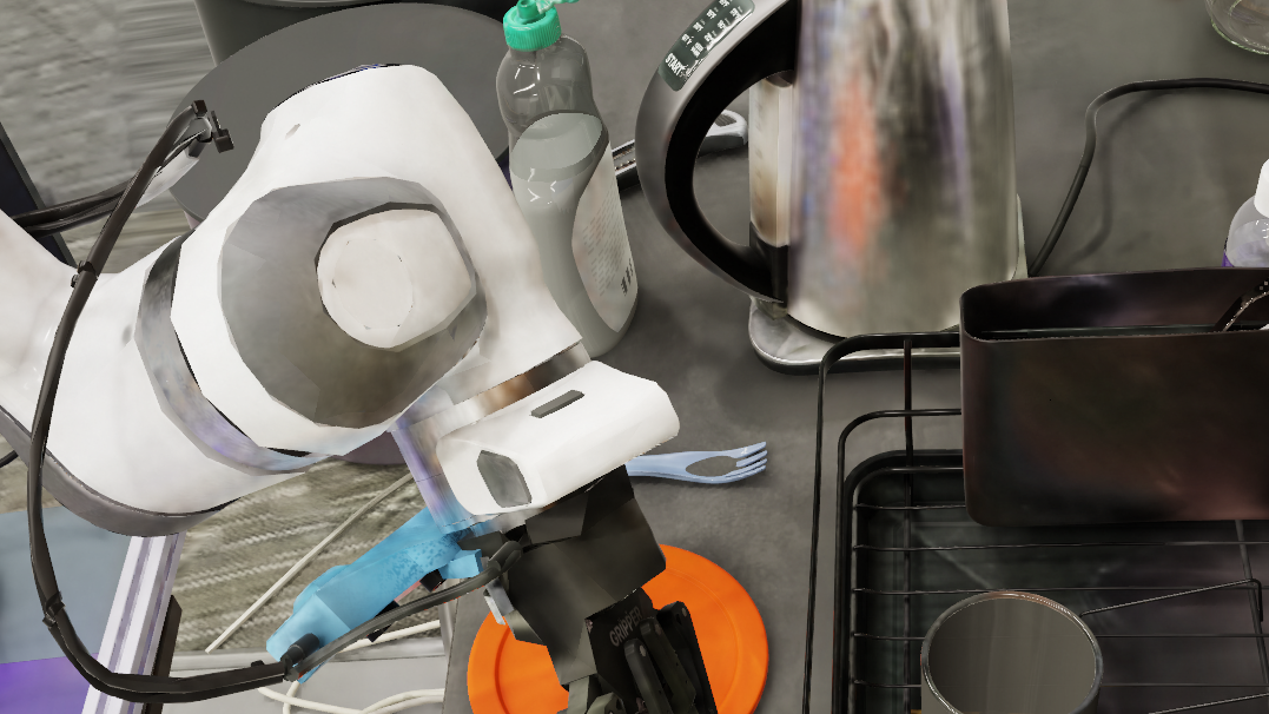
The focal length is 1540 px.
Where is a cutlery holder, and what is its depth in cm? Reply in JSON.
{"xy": [1106, 434], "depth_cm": 70.4}
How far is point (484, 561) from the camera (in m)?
0.619
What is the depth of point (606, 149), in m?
0.881
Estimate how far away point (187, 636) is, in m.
2.023
